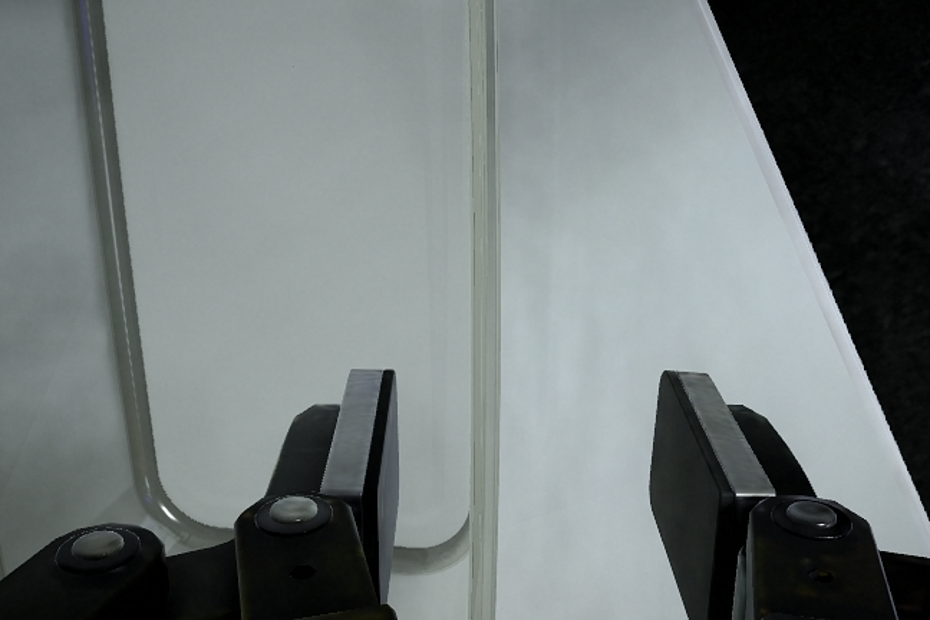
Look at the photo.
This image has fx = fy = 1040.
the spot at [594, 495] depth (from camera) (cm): 24
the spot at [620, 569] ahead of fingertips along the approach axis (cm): 7
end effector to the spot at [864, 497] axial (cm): 6
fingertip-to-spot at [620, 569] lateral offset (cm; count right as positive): +3
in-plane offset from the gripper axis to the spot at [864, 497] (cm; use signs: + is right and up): [+8, -5]
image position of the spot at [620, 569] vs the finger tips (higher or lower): lower
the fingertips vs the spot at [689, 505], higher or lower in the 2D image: higher
